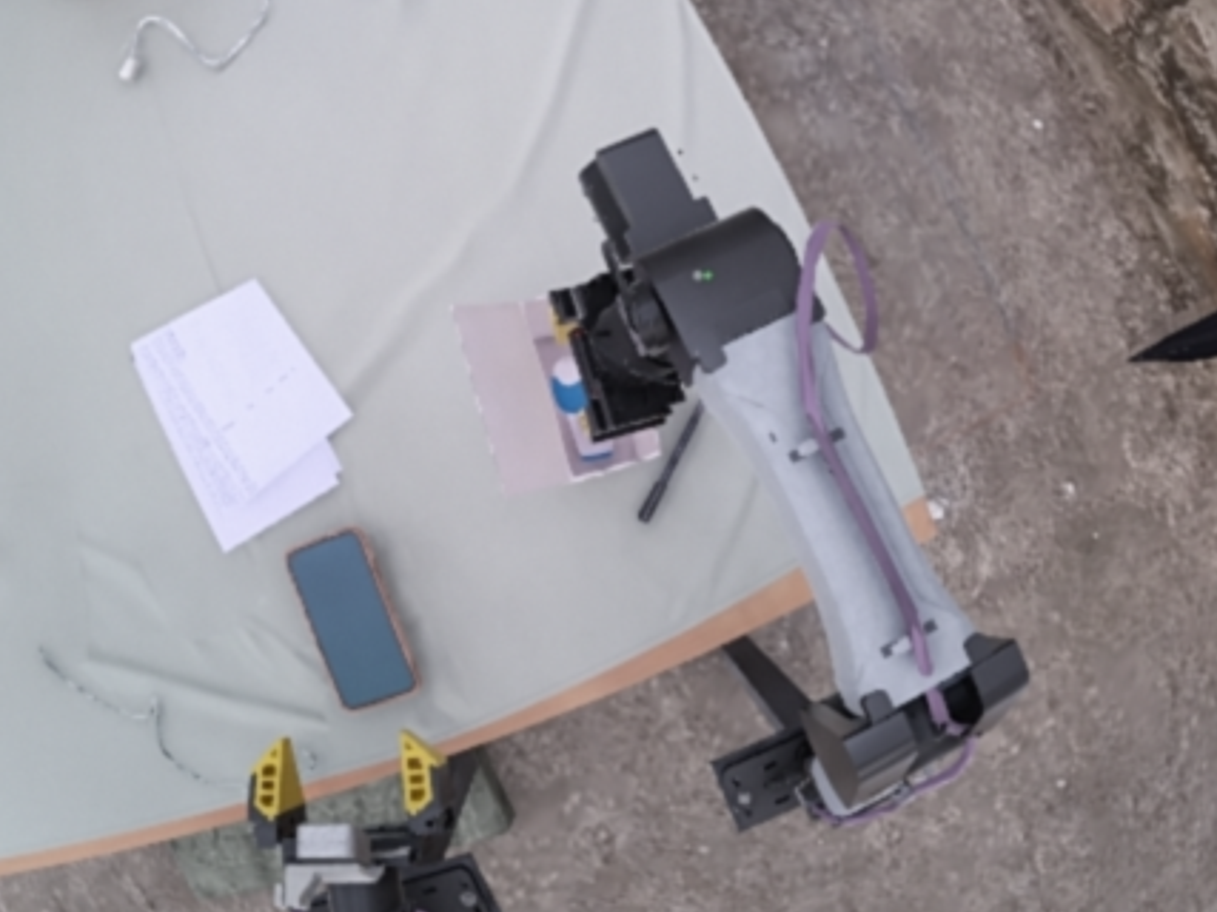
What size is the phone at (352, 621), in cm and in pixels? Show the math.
Actual size ≈ 16.4 cm
Opposite edges: (319, 535), (385, 703)
Size in the image = √((385 − 319)² + (703 − 535)²) = 180 px
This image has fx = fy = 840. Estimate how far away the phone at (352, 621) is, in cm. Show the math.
Distance = focal length × actual size / size in the image = 840 × 16.4 / 180 = 76.5 cm
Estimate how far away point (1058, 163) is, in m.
1.178
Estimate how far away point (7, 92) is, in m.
0.847
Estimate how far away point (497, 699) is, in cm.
74.0
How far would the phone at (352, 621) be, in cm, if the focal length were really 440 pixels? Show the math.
Distance = focal length × actual size / size in the image = 440 × 16.4 / 180 = 40.1 cm
